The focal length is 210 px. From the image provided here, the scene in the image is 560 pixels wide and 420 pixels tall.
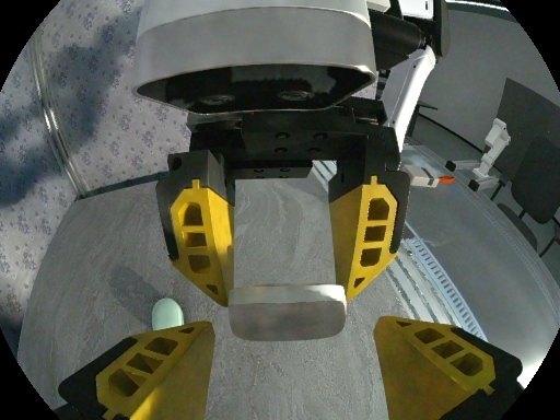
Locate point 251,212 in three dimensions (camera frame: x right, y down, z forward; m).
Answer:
(-0.056, 0.005, 0.401)

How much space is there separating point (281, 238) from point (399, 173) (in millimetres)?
284

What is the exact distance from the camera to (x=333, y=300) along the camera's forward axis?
0.084 meters

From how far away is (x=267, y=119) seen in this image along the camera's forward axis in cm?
7.9

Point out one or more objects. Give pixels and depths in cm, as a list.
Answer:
- white oval charging case (305, 312): 7.9 cm

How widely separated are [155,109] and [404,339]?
0.615 meters

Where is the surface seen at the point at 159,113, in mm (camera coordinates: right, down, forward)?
(-318, -255, 446)

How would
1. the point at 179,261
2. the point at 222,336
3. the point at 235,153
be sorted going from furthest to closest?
the point at 222,336
the point at 235,153
the point at 179,261

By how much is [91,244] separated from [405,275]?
617mm

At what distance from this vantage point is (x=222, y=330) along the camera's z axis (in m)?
0.233

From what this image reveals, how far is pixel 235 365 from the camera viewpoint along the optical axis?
0.199 metres

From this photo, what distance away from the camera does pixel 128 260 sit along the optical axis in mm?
301

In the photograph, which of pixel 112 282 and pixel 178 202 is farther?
pixel 112 282

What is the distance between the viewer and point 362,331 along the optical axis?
230 mm

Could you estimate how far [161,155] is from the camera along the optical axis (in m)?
0.524

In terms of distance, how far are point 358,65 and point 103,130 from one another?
26.22 inches

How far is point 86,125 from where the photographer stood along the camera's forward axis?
37.4 centimetres

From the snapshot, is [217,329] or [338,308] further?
[217,329]
